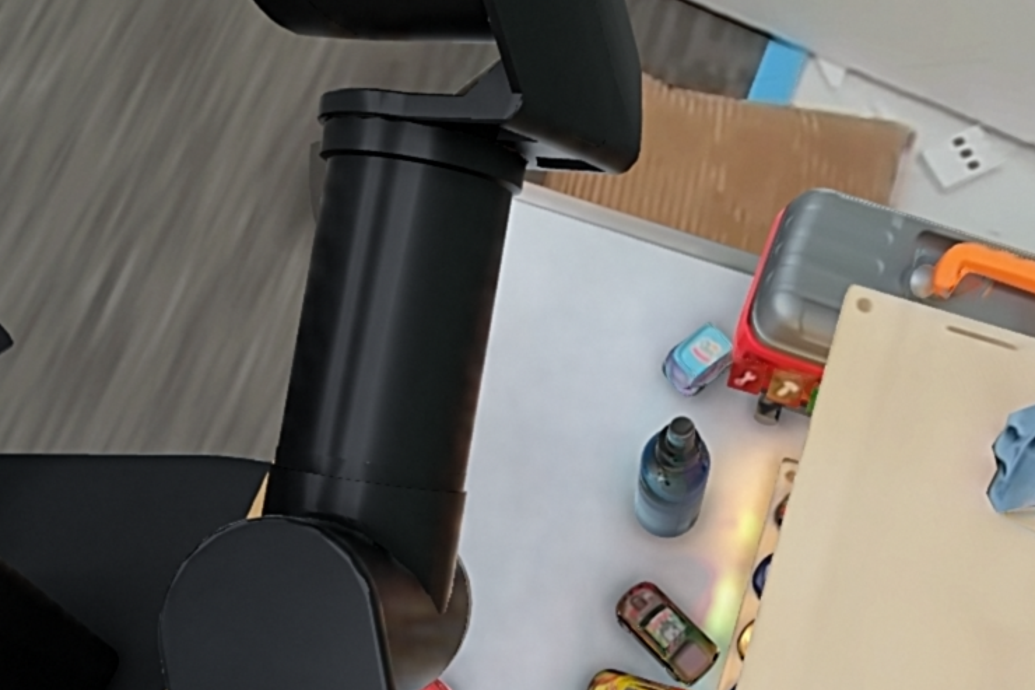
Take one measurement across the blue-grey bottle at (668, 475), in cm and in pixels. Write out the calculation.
Real span: about 3.9 cm
Edges: (639, 471), (707, 482)
Apparent span = sqrt((707 - 639)^2 + (482 - 471)^2) = 69 px
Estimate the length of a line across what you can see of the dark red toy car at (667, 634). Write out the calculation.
Real span: about 6.6 cm
Edges: (625, 592), (706, 673)
Apparent span = sqrt((706 - 625)^2 + (673 - 592)^2) = 115 px
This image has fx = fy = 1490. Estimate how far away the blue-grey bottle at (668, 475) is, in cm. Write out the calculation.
Distance from the camera = focal length * real span / apparent span = 1490 * 3.9 / 69 = 84.2 cm
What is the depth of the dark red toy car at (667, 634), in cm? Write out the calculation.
Distance from the camera = focal length * real span / apparent span = 1490 * 6.6 / 115 = 85.5 cm
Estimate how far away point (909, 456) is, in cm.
66.7
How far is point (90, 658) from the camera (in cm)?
119.7
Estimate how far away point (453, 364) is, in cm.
55.7
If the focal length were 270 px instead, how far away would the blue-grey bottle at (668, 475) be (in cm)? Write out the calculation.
Distance from the camera = focal length * real span / apparent span = 270 * 3.9 / 69 = 15.3 cm
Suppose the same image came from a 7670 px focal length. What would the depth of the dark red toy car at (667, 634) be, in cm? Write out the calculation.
Distance from the camera = focal length * real span / apparent span = 7670 * 6.6 / 115 = 440.2 cm
